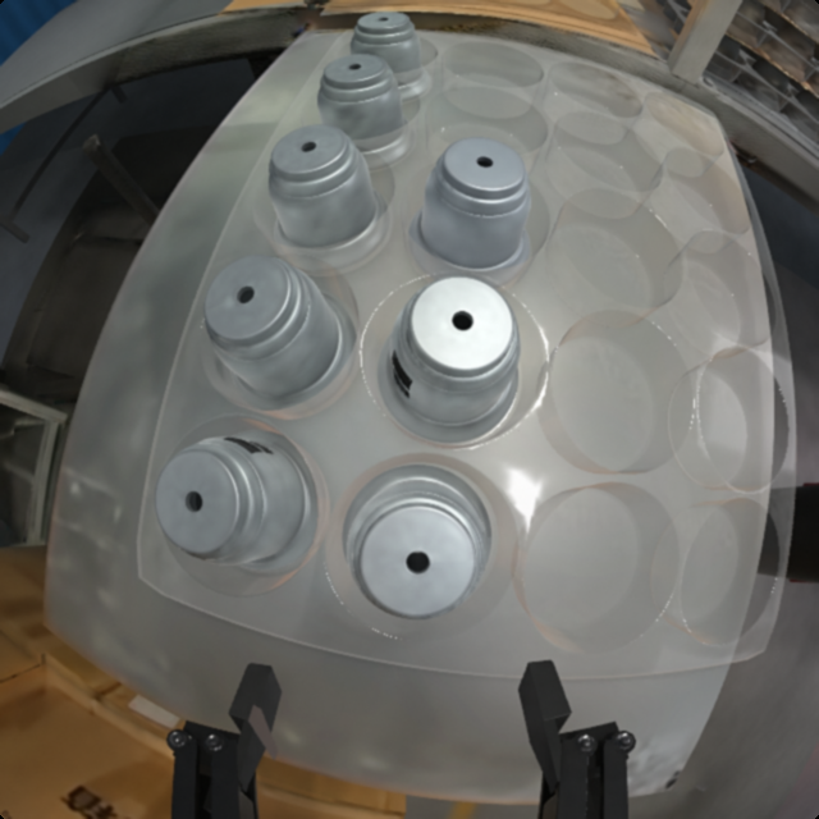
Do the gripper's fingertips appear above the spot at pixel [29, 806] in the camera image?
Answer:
yes
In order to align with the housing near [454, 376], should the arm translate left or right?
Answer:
right
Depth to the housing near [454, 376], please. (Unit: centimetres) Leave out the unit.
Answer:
17.7
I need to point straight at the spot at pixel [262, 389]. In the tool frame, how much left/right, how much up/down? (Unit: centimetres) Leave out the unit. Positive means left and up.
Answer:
(8.5, 4.2)
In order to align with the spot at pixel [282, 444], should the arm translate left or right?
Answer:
left
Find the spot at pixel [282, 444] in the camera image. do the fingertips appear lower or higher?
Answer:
lower
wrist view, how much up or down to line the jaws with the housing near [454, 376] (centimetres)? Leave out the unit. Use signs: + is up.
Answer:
6.0
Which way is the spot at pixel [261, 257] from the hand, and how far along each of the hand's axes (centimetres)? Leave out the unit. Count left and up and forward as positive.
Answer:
(7.3, 11.8, 13.7)
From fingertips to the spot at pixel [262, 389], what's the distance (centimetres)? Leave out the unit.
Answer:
18.3
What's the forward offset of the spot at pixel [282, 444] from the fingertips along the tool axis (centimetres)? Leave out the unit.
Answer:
15.3
